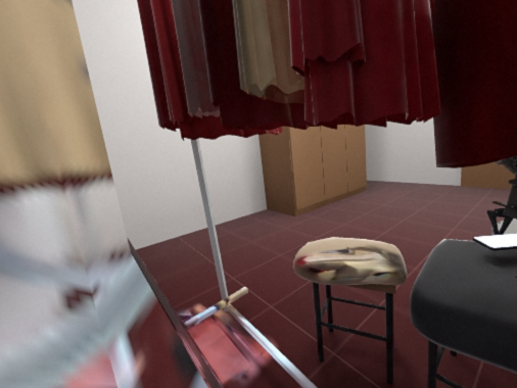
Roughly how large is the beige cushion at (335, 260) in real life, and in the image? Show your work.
Real size ≈ 34.8 cm
Edges: (294, 260), (404, 261)
Size in the image = √((404 − 294)² + (261 − 260)²) = 110 px
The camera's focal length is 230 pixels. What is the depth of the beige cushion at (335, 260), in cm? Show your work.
Depth = focal length × real size ÷ size in the image = 230 × 34.8 ÷ 110 = 72.8 cm
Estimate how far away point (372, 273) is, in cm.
68.5
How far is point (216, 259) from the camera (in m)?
1.136
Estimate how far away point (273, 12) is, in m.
0.344
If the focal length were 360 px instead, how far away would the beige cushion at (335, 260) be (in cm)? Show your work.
Depth = focal length × real size ÷ size in the image = 360 × 34.8 ÷ 110 = 113.9 cm
